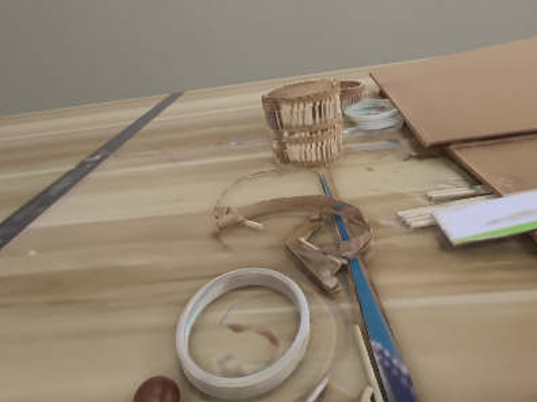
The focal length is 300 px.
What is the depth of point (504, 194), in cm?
27.2
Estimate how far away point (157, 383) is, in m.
0.165
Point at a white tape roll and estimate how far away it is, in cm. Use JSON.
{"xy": [202, 380], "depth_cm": 17.4}
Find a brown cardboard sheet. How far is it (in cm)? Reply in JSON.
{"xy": [507, 158], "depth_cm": 31.9}
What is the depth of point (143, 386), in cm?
16.5
